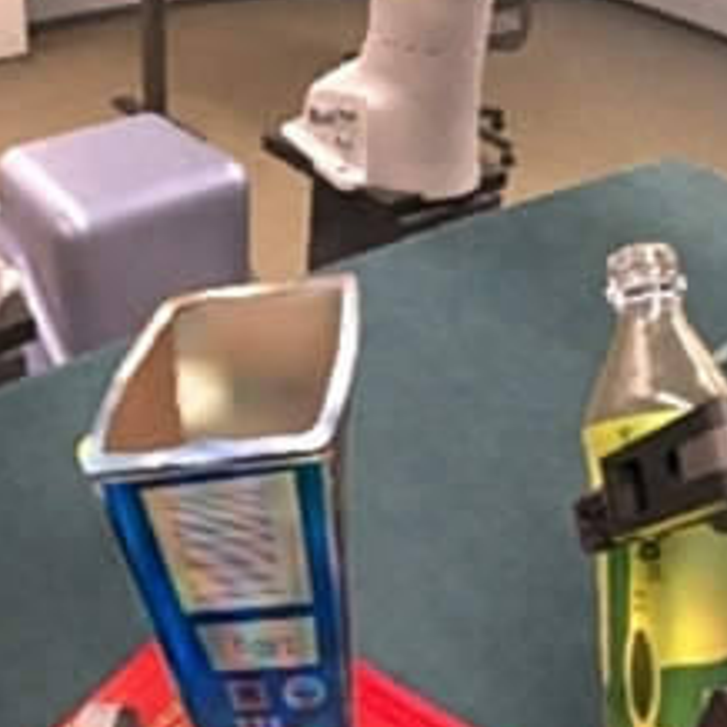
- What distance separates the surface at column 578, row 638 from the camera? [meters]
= 0.385
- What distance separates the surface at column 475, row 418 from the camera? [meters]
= 0.515
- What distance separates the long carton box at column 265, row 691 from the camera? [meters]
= 0.184
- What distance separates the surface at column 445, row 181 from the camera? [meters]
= 0.739
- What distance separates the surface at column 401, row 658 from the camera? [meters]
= 0.368
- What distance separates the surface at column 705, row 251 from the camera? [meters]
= 0.754
